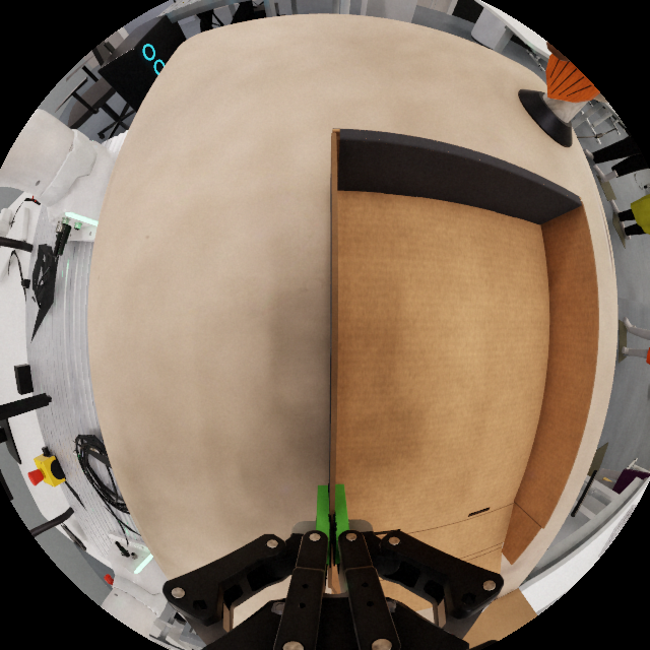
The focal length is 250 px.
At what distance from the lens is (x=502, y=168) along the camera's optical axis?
0.313ft

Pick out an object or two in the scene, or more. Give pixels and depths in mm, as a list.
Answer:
- tray (450, 310): 149 mm

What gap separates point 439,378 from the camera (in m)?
0.150

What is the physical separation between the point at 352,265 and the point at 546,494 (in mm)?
252

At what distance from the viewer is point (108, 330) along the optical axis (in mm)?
158

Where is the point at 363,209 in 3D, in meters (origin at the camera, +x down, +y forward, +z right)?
(-0.075, 0.148, 0.025)

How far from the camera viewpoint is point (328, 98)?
15.3cm

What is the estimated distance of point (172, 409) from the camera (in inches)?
6.26

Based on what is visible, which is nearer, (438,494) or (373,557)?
(373,557)

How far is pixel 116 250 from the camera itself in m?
0.156

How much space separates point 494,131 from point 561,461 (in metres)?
0.307

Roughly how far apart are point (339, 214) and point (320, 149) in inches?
2.49

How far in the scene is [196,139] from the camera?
15.4 cm

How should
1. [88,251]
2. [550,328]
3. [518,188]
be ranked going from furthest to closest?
[88,251] > [550,328] > [518,188]

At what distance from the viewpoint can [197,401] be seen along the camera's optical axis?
6.25 inches

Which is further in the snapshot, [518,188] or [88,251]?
[88,251]

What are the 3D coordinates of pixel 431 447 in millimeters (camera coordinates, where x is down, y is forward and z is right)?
(87, 151, 75)

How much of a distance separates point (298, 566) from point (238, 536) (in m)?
0.159
